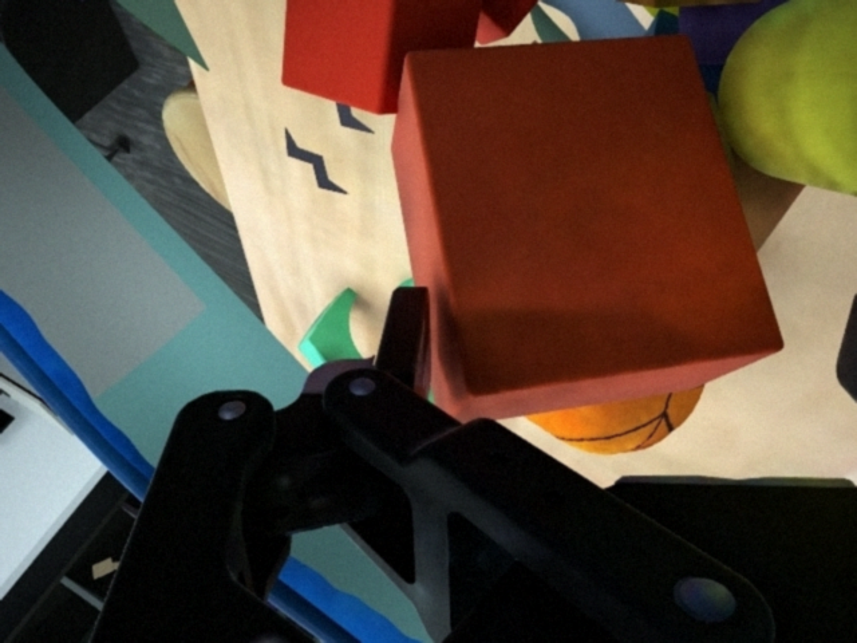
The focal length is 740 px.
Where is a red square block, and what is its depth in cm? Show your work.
Location: (565, 235)
Edges: (552, 42), (613, 401)
Span in pixels = √((613 - 552)² + (401 - 42)²) = 364 px
True span ≈ 7.9 cm
Depth = focal length · true span / span in pixels = 740 · 7.9 / 364 = 16.1 cm
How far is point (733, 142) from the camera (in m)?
0.17
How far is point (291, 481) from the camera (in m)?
0.11
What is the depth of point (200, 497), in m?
0.09
